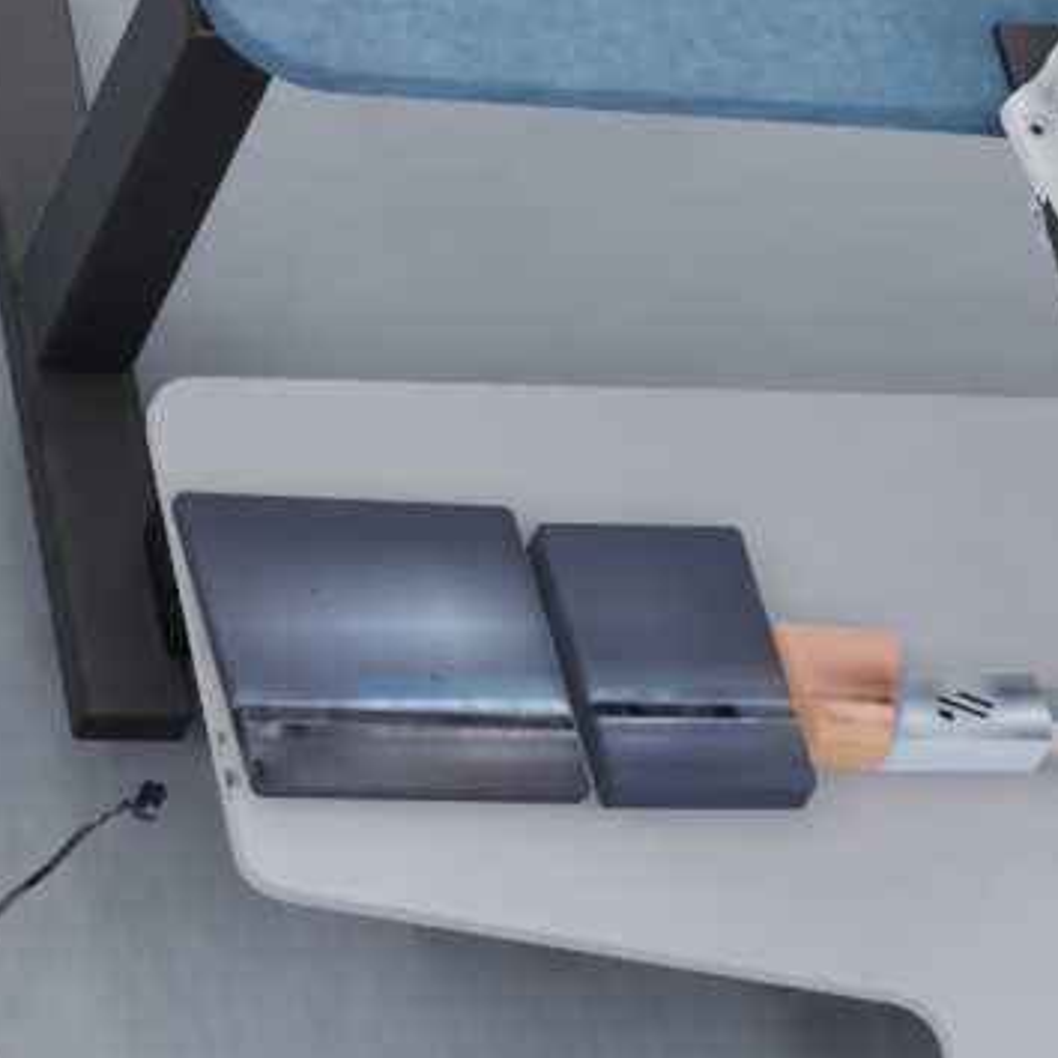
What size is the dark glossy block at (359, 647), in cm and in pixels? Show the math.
Physical size ≈ 20.3 cm
Endpoints: (209, 644), (552, 652)
Apparent size = sqrt((552 - 209)^2 + (652 - 644)^2) = 343 px
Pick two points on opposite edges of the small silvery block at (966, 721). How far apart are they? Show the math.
Physical size ≈ 5.7 cm
Endpoints: (966, 672), (966, 771)
Apparent size = 771 - 672 = 99 px
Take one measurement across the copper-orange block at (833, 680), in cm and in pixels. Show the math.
Physical size ≈ 8.2 cm
Endpoints: (827, 764), (838, 628)
Apparent size = sqrt((838 - 827)^2 + (764 - 628)^2) = 136 px
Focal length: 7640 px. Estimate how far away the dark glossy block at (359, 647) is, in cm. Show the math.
Depth = focal length * physical size / apparent size = 7640 * 20.3 / 343 = 452.2 cm
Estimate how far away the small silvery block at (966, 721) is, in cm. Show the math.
Depth = focal length * physical size / apparent size = 7640 * 5.7 / 99 = 439.9 cm
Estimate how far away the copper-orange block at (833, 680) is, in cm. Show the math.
Depth = focal length * physical size / apparent size = 7640 * 8.2 / 136 = 460.6 cm
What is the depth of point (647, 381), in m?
4.742
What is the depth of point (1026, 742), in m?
4.409
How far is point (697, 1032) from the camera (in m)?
4.481
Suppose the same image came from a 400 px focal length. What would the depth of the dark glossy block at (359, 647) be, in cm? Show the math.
Depth = focal length * physical size / apparent size = 400 * 20.3 / 343 = 23.7 cm
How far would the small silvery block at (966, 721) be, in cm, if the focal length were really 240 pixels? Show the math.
Depth = focal length * physical size / apparent size = 240 * 5.7 / 99 = 13.8 cm
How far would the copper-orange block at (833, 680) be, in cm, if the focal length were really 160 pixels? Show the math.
Depth = focal length * physical size / apparent size = 160 * 8.2 / 136 = 9.6 cm
